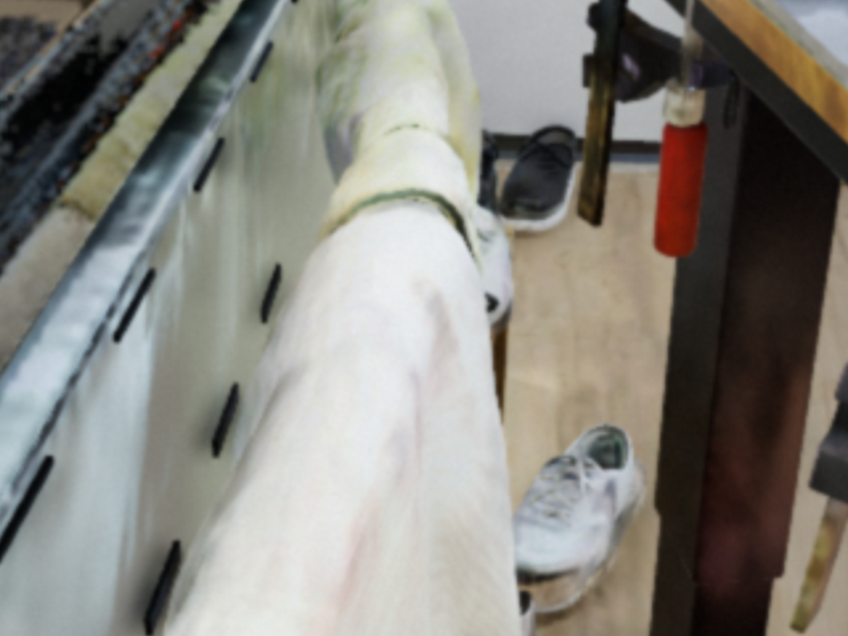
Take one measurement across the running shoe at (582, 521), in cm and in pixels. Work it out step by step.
Actual size ~ 11.4 cm
Edges: (525, 493), (622, 541)
Size in the image = sqrt((622 - 525)**2 + (541 - 493)**2) = 108 px
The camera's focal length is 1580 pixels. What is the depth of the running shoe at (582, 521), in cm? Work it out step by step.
Depth = focal length * actual size / size in the image = 1580 * 11.4 / 108 = 166.8 cm
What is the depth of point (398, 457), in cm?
36.0
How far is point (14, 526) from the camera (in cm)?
29.4
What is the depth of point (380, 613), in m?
0.346
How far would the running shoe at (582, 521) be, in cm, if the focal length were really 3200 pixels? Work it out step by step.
Depth = focal length * actual size / size in the image = 3200 * 11.4 / 108 = 337.8 cm
